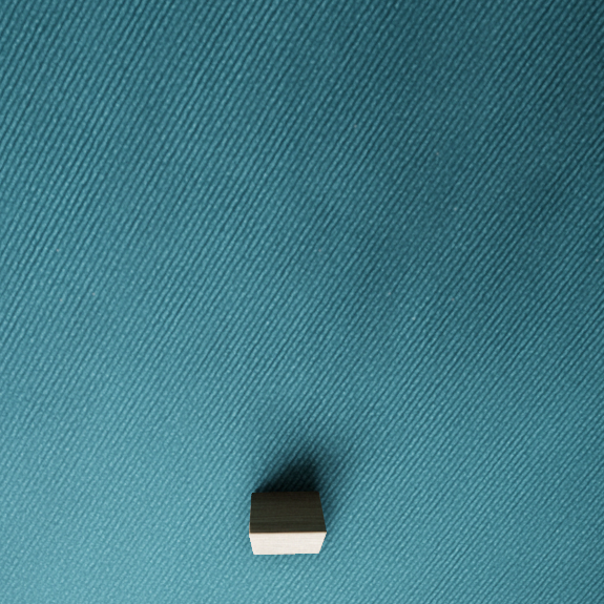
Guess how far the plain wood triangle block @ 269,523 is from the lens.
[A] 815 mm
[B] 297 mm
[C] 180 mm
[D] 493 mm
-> [C]
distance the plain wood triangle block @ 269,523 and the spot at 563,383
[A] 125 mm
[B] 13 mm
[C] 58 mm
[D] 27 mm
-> [A]
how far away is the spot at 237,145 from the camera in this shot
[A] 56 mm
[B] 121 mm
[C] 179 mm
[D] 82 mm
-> [C]
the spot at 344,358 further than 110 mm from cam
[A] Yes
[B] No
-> [A]
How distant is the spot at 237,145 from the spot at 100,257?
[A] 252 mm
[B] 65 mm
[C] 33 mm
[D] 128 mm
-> [B]
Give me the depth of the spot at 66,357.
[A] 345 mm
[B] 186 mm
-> [B]
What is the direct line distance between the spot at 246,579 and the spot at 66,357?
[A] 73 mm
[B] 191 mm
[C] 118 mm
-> [C]
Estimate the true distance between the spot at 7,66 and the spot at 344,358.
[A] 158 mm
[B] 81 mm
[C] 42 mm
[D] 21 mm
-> [A]
